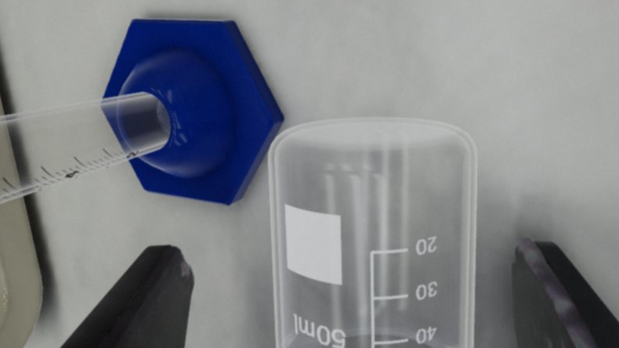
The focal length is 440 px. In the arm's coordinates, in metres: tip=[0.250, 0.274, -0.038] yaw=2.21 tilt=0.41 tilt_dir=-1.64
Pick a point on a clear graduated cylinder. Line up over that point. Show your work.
Clear graduated cylinder: at (187, 148)
Spot straight below the gripper: (388, 235)
Gap right in the picture ≈ -0.050 m
Gap up in the picture ≈ 0.022 m
Picture right, in the arm's axes = (cos(yaw), sin(yaw)) = (cos(2.21), sin(2.21)) = (-0.597, 0.803)
Picture up, in the arm's axes = (-sin(yaw), cos(yaw)) = (-0.803, -0.597)
Move = gap right · picture right + gap up · picture up = -0.050 · (-0.597, 0.803) + 0.022 · (-0.803, -0.597) = (0.012, -0.053) m
Target = tip + move = (0.250, 0.274) + (0.012, -0.053) = (0.262, 0.221) m
Length of the move = √(0.012² + (-0.053)²) = 0.054 m
Lined up to begin with (within 0.02 m)? 0.054 ≥ 0.02, so no
